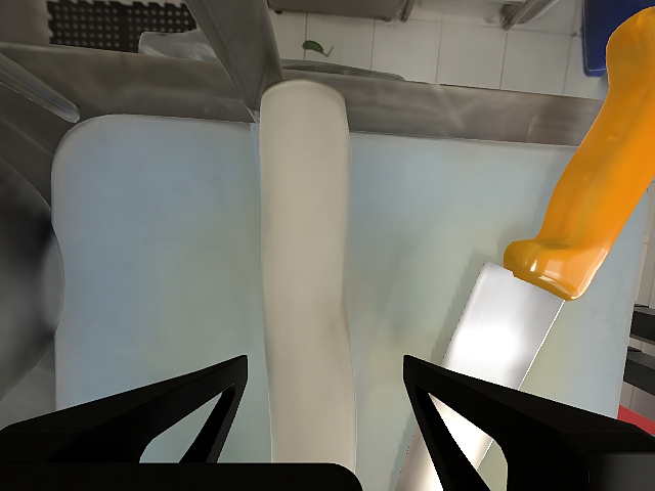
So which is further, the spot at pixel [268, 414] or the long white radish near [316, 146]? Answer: The spot at pixel [268, 414].
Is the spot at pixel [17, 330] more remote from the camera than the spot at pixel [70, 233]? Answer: Nope.
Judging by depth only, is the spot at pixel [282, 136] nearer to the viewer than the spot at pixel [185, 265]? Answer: Yep.
